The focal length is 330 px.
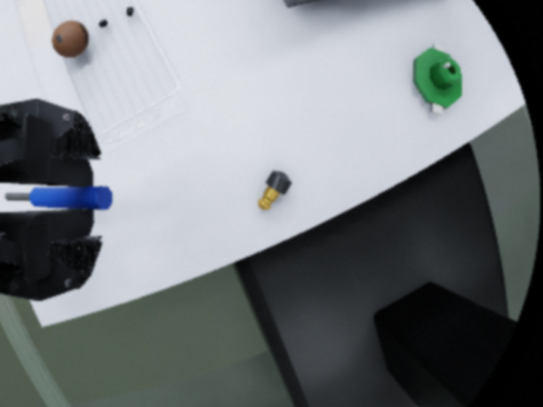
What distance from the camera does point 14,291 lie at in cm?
9.3

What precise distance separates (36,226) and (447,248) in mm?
714

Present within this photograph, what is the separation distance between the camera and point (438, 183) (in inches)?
24.88

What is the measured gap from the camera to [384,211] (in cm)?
62.1

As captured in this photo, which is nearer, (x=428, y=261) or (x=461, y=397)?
(x=461, y=397)

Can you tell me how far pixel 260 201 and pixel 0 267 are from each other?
0.204m

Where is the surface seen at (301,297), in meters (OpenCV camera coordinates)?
(0.060, 0.175, 0.611)

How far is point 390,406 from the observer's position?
65.0 cm

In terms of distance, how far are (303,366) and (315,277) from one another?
188 mm

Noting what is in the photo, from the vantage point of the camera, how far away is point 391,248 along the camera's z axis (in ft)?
2.054

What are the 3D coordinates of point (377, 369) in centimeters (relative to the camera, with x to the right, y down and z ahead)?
(23.6, 35.4, 63.8)

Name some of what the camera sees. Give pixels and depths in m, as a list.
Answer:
- clear plastic bin [137,86]: 0.267 m
- nozzle [278,185]: 0.269 m
- brown ball [70,31]: 0.223 m
- punch [43,198]: 0.181 m
- green flanged fitting [441,72]: 0.268 m

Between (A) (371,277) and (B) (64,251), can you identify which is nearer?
(B) (64,251)

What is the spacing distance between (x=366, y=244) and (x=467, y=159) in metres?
0.291

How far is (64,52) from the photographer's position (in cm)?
23.2

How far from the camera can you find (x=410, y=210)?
0.627 metres

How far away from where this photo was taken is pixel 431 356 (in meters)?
0.421

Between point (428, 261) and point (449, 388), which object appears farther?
point (428, 261)
